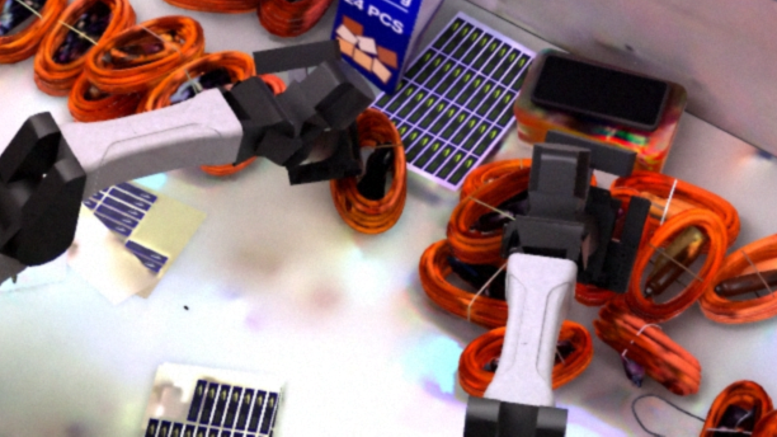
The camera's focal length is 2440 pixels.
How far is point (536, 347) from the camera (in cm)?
223.0
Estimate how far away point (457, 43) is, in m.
2.860
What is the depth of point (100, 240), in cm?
272.2
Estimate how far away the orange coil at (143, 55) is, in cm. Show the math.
Real span ≈ 14.5 cm
Endpoints: (90, 83), (201, 27)
Span in the image = sqrt((201 - 90)^2 + (83 - 27)^2) = 124 px
Distance = focal length * real span / span in the image = 2440 * 14.5 / 124 = 285.3 cm
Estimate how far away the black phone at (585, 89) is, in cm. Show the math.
Real span ≈ 14.7 cm
Endpoints: (536, 77), (663, 108)
Span in the image = sqrt((663 - 536)^2 + (108 - 77)^2) = 131 px
Distance = focal length * real span / span in the image = 2440 * 14.7 / 131 = 273.8 cm
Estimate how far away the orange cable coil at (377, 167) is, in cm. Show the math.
Real span ≈ 12.7 cm
Endpoints: (352, 228), (395, 127)
Span in the image = sqrt((395 - 352)^2 + (228 - 127)^2) = 110 px
Distance = focal length * real span / span in the image = 2440 * 12.7 / 110 = 281.7 cm
